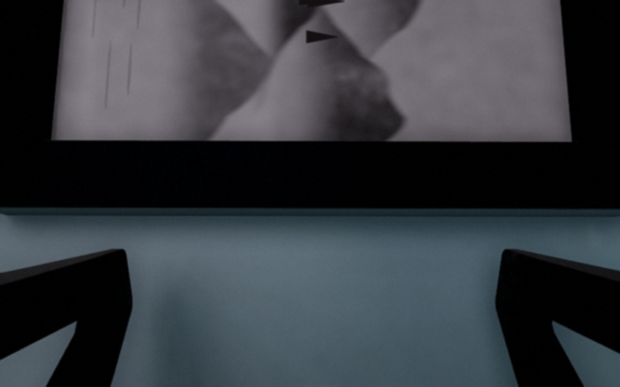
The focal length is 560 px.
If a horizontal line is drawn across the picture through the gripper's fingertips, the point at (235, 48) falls above it.
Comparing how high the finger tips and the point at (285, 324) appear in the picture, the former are higher.
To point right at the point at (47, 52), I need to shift 0.062m to the left and 0.043m up.
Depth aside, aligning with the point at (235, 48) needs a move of 0.019m to the left and 0.043m up.
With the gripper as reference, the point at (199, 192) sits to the left.
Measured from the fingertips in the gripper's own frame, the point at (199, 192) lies 0.025m to the left, 0.015m up and 0.010m forward.
